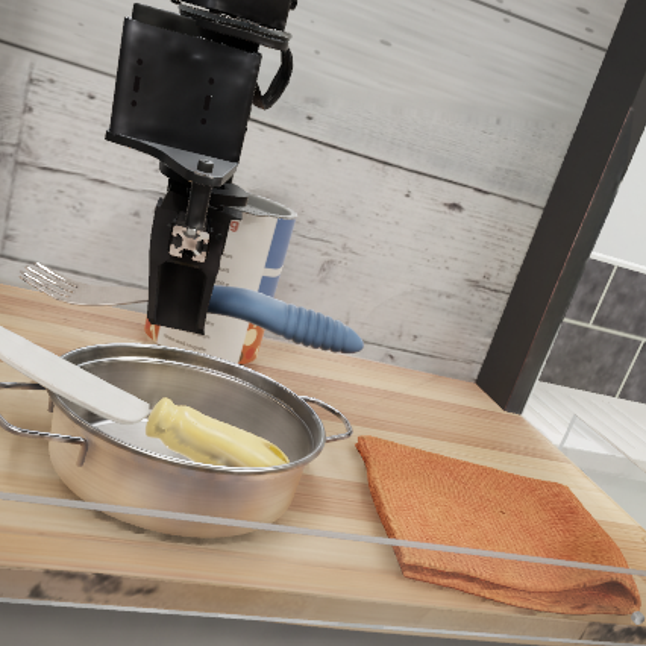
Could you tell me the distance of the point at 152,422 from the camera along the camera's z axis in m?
0.251

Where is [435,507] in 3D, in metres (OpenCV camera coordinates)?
(0.044, 0.073, 0.294)

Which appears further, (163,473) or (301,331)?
(301,331)

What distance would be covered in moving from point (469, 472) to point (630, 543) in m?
0.077

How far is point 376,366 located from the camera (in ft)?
1.555

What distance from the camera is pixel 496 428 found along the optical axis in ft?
1.405

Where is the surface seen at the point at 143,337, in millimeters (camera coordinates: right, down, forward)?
(-94, 8, 399)

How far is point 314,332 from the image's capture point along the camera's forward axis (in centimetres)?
30.3

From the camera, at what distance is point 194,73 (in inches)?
10.43

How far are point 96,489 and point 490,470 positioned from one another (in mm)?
191

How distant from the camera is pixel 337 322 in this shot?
1.026 ft

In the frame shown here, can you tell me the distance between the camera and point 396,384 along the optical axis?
1.478 ft

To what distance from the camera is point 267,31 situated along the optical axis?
0.261 m

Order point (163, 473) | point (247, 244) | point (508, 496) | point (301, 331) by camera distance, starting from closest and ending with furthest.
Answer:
point (163, 473)
point (301, 331)
point (508, 496)
point (247, 244)

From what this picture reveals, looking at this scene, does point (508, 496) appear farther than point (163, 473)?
Yes

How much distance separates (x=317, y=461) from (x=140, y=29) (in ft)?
0.568

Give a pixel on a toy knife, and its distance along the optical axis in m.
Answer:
[222,437], 0.256 m

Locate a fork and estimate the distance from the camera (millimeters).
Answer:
[276,311], 302 millimeters

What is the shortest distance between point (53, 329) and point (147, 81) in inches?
6.07
